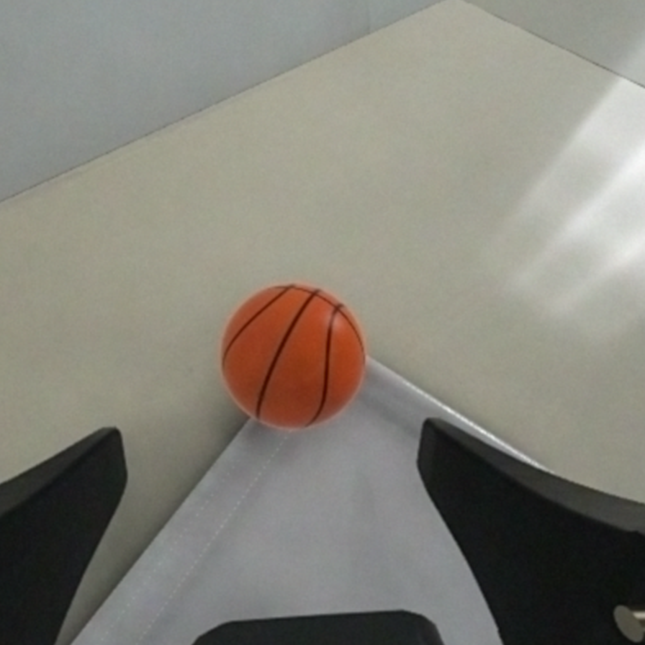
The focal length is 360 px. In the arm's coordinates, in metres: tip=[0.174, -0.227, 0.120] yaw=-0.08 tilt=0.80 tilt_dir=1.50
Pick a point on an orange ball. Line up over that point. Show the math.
Orange ball: at (318, 367)
Where the gripper would land: (276, 472)
Gap right in the image ≈ 0.013 m
Gap up in the image ≈ 0.024 m
Image right, in the arm's axes = (cos(yaw), sin(yaw)) = (cos(-0.08), sin(-0.08)) = (0.997, -0.080)
Image up, in the arm's axes = (-sin(yaw), cos(yaw)) = (0.080, 0.997)
Move = gap right × image right + gap up × image up = 0.013 × (0.997, -0.080) + 0.024 × (0.080, 0.997) = (0.015, 0.023) m
Target = tip + move = (0.174, -0.227) + (0.015, 0.023) = (0.189, -0.204) m
Distance to move = √(0.015² + 0.023²) = 0.027 m
Already lined up (within 0.02 m)? 0.027 ≥ 0.02, so no
